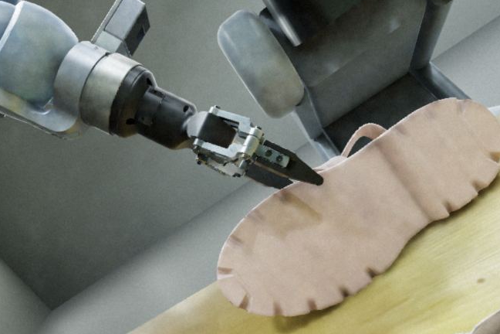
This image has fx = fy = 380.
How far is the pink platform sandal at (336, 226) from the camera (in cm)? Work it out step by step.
Physical size ≈ 28.5 cm
Edges: (233, 304), (490, 111)
Apparent size = √((490 - 233)² + (304 - 111)²) = 321 px
Depth = focal length · physical size / apparent size = 380 · 28.5 / 321 = 33.7 cm
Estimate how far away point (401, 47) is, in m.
0.487
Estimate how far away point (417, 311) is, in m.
0.281
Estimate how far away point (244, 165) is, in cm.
40.6
